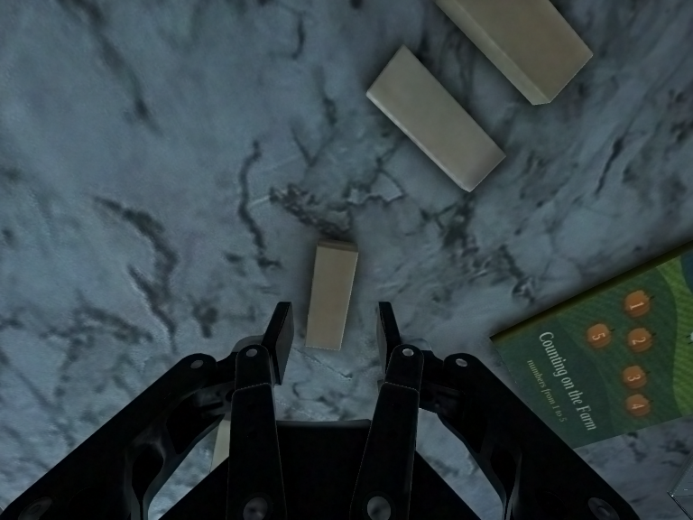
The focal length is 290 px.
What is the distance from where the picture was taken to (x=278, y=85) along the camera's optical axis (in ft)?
0.502

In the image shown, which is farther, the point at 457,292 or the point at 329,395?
the point at 329,395

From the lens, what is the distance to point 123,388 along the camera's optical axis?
239mm

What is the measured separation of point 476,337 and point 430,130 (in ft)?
0.497

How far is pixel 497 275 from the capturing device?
0.197 m

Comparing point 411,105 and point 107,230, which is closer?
point 411,105

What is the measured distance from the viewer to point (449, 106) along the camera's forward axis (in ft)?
0.470

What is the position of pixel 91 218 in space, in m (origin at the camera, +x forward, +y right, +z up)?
(0.182, -0.158, 0.025)

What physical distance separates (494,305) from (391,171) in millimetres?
120

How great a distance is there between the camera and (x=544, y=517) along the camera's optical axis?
0.062m

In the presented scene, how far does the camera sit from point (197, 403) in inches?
4.09

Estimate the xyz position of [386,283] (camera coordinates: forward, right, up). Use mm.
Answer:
(200, 27, -16)

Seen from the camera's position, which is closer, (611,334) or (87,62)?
(87,62)

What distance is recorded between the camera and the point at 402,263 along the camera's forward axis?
19.4 cm

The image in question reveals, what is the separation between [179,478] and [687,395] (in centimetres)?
43.6

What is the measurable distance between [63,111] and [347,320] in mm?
204

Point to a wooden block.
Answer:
(330, 287)

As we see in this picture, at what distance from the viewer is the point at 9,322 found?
21.3 cm
